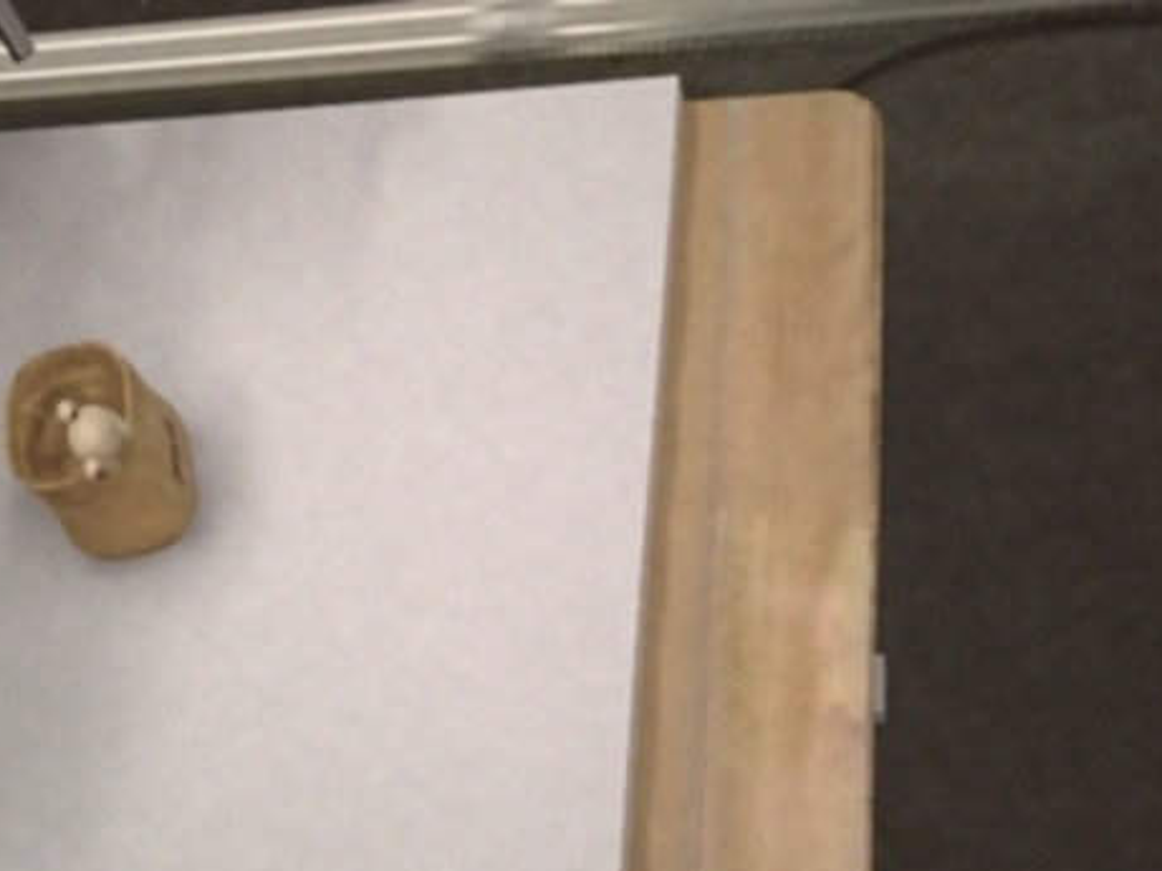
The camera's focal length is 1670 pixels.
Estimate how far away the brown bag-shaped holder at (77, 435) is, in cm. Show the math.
Real size: about 10.9 cm
Opposite edges: (27, 363), (178, 542)
Apparent size = sqrt((178 - 27)^2 + (542 - 363)^2) = 234 px
Depth = focal length * real size / apparent size = 1670 * 10.9 / 234 = 77.8 cm
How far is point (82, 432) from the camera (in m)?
0.723
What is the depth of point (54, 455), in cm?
80.7
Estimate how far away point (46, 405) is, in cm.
79.9
